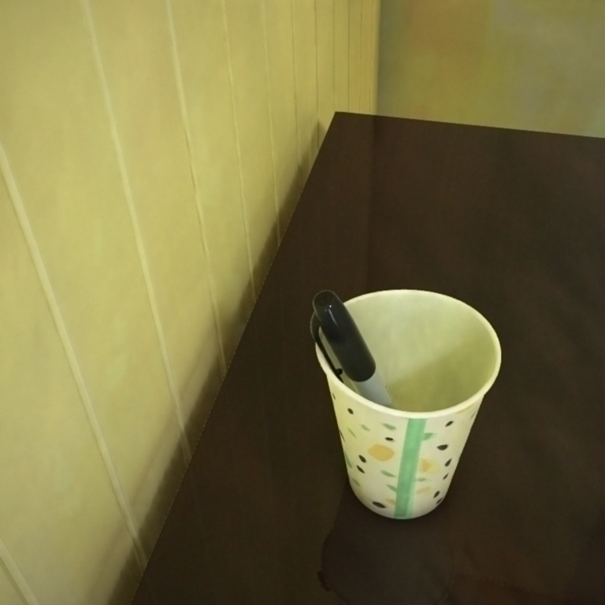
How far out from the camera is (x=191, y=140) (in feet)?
1.55

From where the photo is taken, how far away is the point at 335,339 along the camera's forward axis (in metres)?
0.38

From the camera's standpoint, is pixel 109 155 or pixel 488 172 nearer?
pixel 109 155

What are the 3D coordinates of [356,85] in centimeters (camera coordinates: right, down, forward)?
(7.2, -28.8, 103.3)

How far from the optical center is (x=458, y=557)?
424 millimetres

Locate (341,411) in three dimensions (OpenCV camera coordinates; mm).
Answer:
(20, 56, 397)

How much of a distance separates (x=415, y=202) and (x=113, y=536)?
14.61 inches

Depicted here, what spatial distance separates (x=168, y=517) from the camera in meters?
0.45

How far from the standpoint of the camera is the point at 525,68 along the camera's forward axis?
114.8cm

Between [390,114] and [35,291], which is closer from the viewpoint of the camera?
[35,291]

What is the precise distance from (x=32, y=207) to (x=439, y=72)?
3.225ft

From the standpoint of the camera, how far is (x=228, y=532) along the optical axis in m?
0.44

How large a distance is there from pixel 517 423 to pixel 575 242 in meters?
0.20

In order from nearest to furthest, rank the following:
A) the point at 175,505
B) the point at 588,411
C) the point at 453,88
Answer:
the point at 175,505
the point at 588,411
the point at 453,88

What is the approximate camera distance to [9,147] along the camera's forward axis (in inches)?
11.46

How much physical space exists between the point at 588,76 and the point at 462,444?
0.89m

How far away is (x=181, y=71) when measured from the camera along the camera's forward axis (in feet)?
1.45

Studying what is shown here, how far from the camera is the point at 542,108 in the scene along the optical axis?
3.877ft

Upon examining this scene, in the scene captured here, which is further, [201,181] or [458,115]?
[458,115]

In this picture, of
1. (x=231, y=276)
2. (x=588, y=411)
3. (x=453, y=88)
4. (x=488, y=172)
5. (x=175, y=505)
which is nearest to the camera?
(x=175, y=505)

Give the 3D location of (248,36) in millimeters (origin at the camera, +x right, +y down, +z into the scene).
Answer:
(-38, -189, 554)

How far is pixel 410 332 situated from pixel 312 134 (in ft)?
1.38

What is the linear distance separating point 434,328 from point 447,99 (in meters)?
0.86
